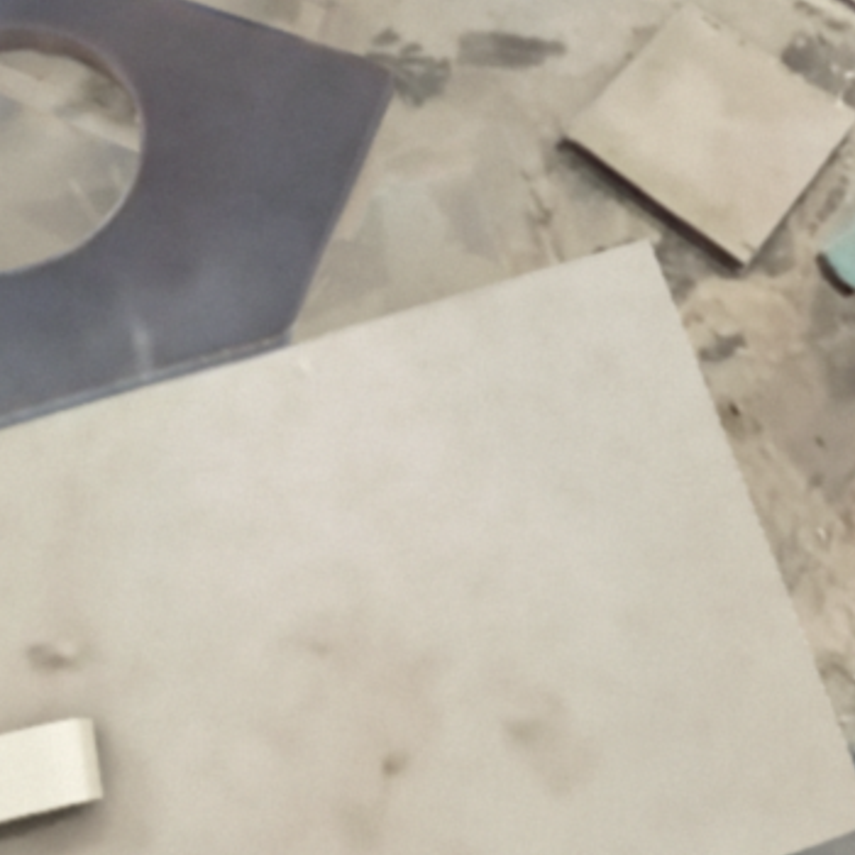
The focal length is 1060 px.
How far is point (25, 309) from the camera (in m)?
0.36
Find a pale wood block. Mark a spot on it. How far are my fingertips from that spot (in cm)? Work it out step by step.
Where the fingertips would meet: at (525, 807), depth ≈ 8.2 cm
Pale wood block: at (30, 763), depth ≈ 29.4 cm
Forward = object depth - fingertip depth = 29.4 - 8.2 = 21.2 cm
Right of the fingertips ≈ -14.0 cm
Down from the fingertips ≈ 5.3 cm
Total distance = √(forward² + right² + down²) = √(21.2² + (-14.0)² + 5.3²) = 26.0 cm
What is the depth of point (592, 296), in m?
0.36
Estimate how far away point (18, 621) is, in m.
0.32
